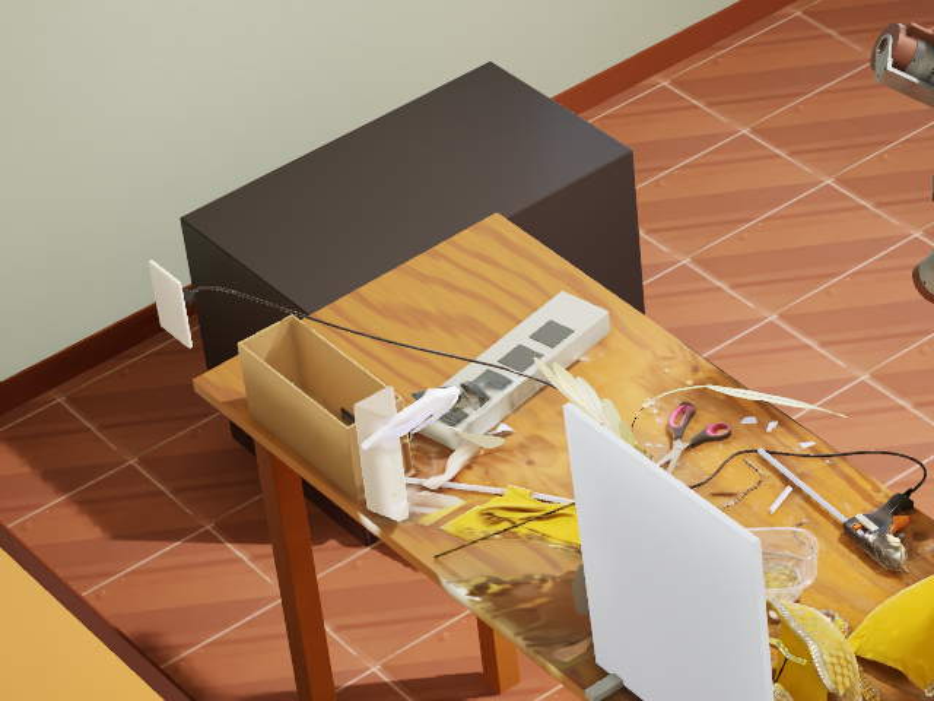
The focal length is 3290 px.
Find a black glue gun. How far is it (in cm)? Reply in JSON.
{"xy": [874, 545], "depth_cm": 428.0}
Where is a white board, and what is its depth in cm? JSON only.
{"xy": [664, 555], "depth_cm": 388.4}
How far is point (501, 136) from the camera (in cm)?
573.1
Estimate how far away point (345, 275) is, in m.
5.45
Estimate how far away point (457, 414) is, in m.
4.55
